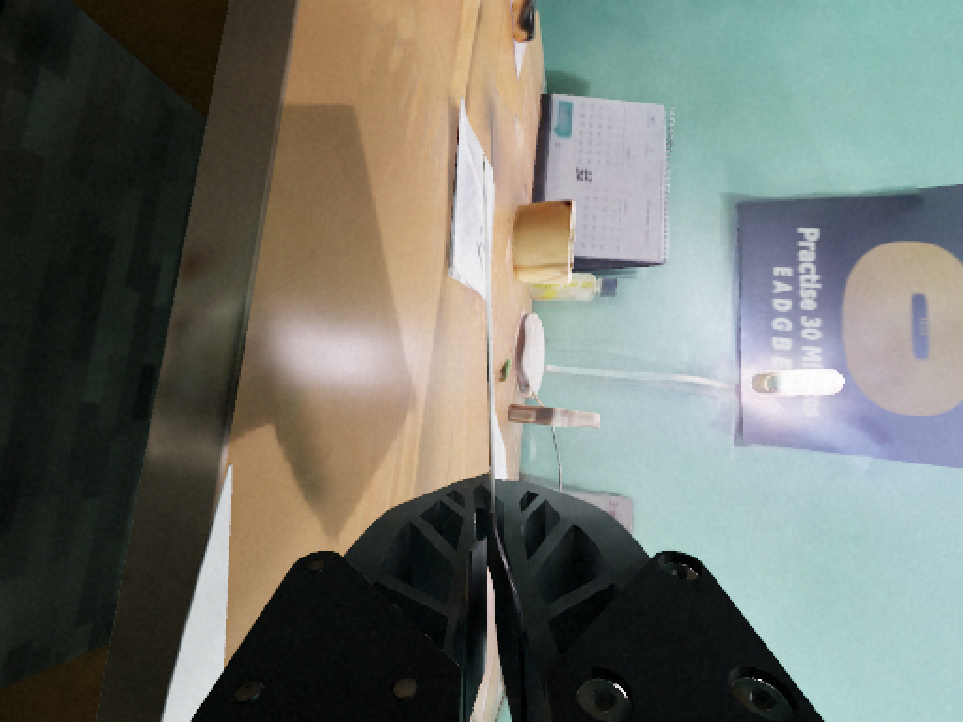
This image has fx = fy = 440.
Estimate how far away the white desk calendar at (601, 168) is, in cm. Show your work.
Physical size ~ 25.0 cm
Edge pixels: (599, 270), (604, 100)
Size in pixels = sqrt((604 - 599)**2 + (270 - 100)**2) = 170 px
Distance from the camera = focal length * physical size / size in pixels = 440 * 25.0 / 170 = 64.7 cm
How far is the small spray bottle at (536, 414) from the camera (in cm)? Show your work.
Physical size ~ 6.9 cm
Edge pixels: (508, 412), (565, 417)
Size in pixels = sqrt((565 - 508)**2 + (417 - 412)**2) = 57 px
Distance from the camera = focal length * physical size / size in pixels = 440 * 6.9 / 57 = 53.3 cm
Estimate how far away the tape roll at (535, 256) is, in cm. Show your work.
Physical size ~ 9.4 cm
Edge pixels: (542, 201), (542, 283)
Size in pixels = 283 - 201 = 82 px
Distance from the camera = focal length * physical size / size in pixels = 440 * 9.4 / 82 = 50.4 cm
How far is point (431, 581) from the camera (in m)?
0.081
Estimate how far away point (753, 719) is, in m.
0.040
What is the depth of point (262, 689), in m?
0.043
